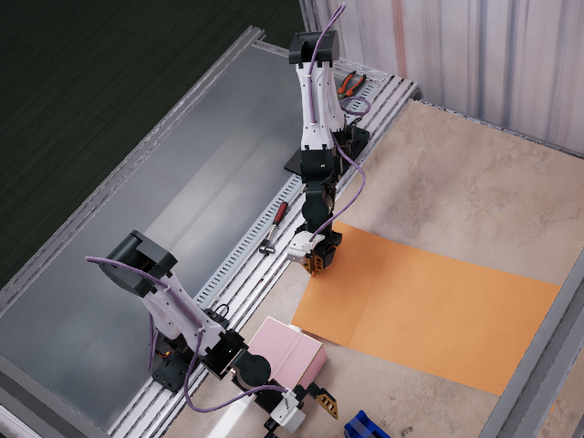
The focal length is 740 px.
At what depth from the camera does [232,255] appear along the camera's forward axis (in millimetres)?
1780

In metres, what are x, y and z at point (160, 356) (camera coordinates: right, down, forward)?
(-0.294, 0.306, 1.642)

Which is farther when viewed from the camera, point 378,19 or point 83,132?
point 83,132

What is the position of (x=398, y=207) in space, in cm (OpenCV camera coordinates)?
(25.5, -2.7, 177.0)

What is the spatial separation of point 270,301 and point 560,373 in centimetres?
120.6

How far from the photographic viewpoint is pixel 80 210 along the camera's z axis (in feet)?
6.417

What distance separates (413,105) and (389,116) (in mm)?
73

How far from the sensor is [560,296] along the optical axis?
538mm

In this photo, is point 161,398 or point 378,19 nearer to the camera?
point 161,398

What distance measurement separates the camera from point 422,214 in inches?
68.71

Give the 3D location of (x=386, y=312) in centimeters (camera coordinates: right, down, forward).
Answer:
(20.7, 20.5, 161.2)

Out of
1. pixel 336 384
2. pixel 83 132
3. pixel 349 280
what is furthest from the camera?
pixel 83 132

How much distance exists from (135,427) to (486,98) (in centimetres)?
116.1

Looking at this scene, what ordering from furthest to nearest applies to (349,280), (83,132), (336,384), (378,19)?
(83,132), (378,19), (349,280), (336,384)

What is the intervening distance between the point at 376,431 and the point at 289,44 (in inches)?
90.48

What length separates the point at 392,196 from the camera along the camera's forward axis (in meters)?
1.791

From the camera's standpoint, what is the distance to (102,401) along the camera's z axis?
1.620m

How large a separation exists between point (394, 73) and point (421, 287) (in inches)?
26.54

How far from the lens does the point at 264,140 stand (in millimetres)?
1977

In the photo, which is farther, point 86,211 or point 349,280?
point 86,211

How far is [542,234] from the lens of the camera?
1656mm

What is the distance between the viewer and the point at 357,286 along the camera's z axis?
165.1 centimetres

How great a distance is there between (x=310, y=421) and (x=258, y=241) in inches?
18.57
